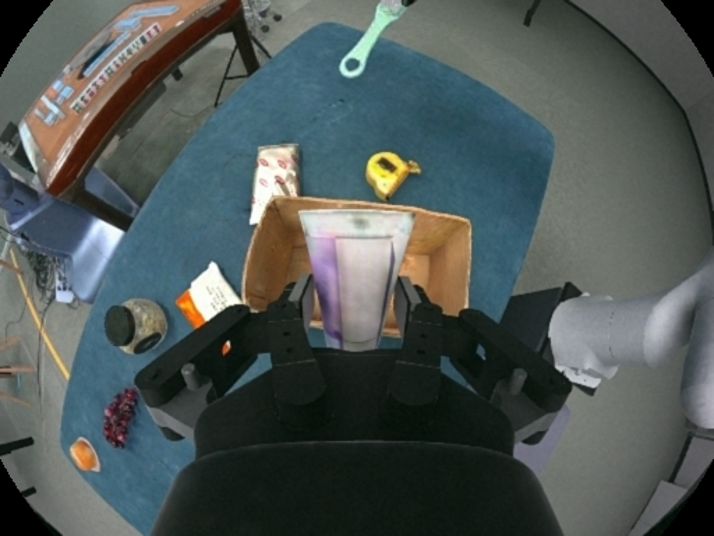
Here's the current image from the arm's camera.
camera depth of the yellow tape measure at (x=385, y=165): 0.438m
Euclidean distance the mint green hairbrush at (x=366, y=45) to the jar at (x=155, y=324): 0.497m
distance from camera to the mahjong tiles at (x=134, y=43): 0.524m
distance camera to the mint green hairbrush at (x=366, y=45): 0.250m
measured distance the mahjong tiles at (x=134, y=43) to the yellow tape measure at (x=385, y=165): 1.043m
the jar at (x=155, y=324) distance from viewpoint: 0.363m
camera range to the dark red grapes at (x=122, y=420): 0.342m
camera-nearest of the point at (x=240, y=405) and the point at (x=381, y=242): The point at (x=240, y=405)
